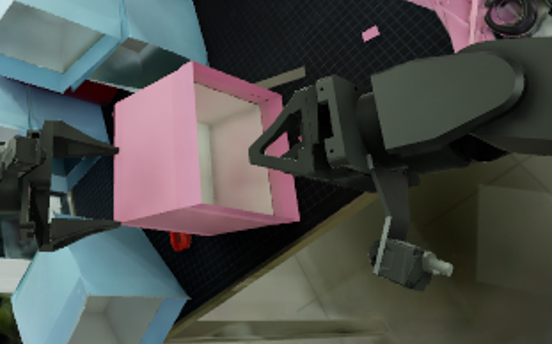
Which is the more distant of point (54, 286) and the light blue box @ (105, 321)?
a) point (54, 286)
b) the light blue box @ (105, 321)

b

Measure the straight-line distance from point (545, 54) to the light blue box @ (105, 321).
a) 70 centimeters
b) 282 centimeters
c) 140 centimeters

a

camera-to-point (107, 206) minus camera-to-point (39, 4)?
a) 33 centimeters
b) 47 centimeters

a

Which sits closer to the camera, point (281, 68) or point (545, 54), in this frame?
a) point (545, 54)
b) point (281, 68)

a

